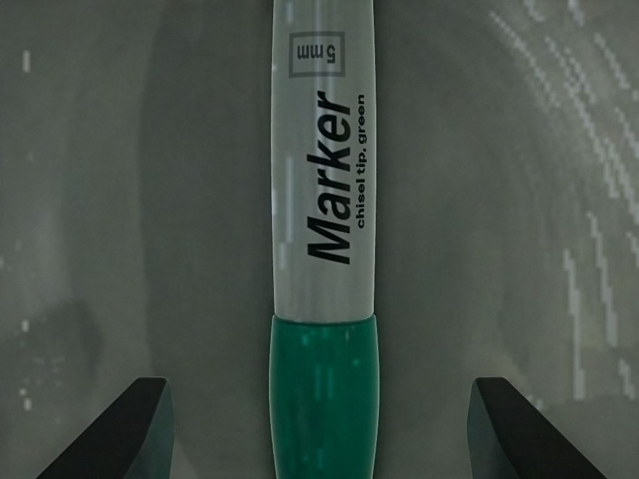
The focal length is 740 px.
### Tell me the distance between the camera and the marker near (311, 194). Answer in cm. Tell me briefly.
Maybe 13.6 cm.

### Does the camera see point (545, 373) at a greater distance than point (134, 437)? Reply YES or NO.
YES

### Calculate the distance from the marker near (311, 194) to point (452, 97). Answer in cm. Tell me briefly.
Around 5.3 cm.

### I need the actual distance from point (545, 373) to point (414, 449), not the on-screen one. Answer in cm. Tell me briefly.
~3.5 cm

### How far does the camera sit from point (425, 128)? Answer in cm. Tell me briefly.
It's roughly 17.2 cm from the lens.

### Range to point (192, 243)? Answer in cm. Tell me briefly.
Around 17.2 cm.

